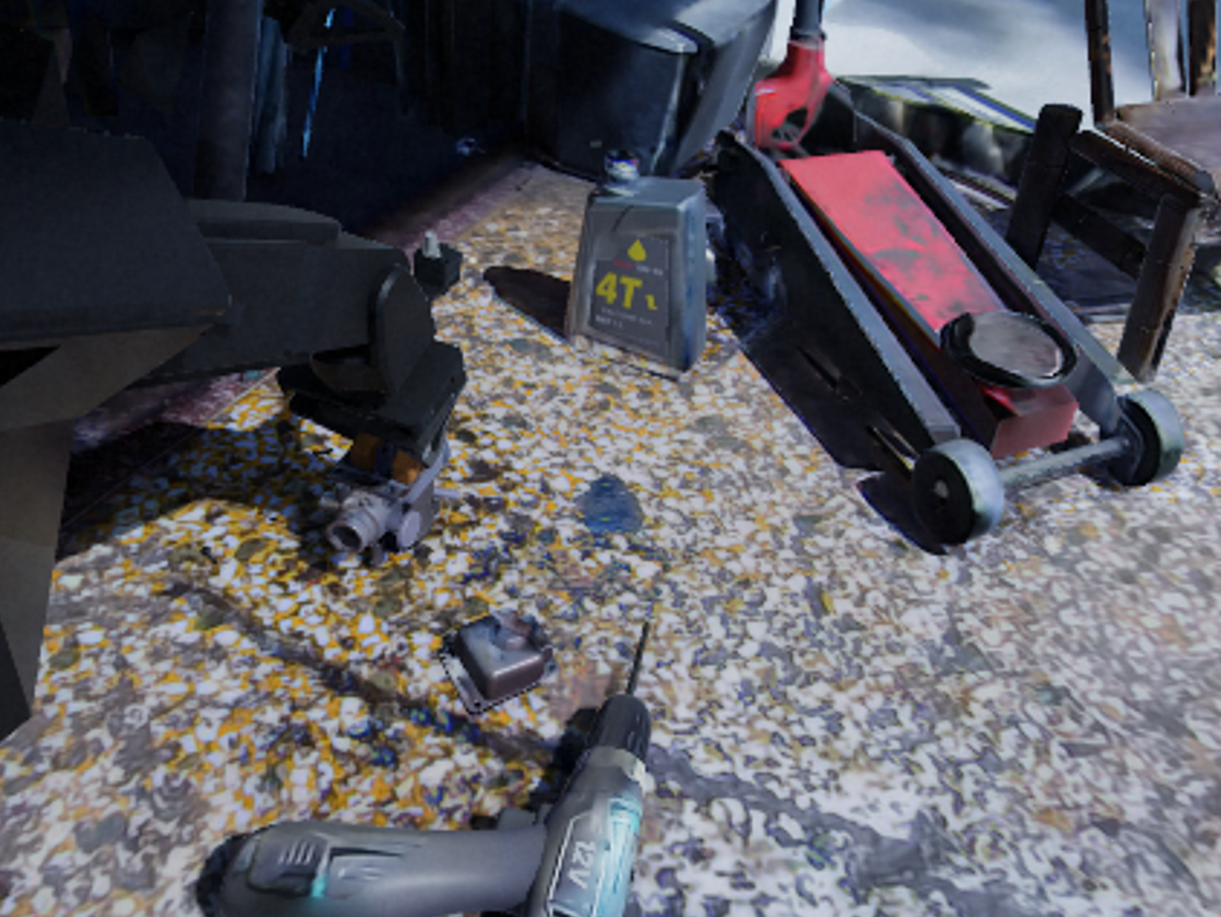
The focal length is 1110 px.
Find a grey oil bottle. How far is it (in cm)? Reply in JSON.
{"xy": [643, 296], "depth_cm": 100.4}
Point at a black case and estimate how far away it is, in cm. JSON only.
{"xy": [620, 39], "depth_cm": 122.4}
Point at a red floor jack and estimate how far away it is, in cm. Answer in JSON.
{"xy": [805, 177], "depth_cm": 113.3}
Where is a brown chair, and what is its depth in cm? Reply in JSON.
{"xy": [1219, 160], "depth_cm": 112.2}
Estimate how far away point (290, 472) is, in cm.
87.6
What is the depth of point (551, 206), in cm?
128.6
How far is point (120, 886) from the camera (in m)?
0.603
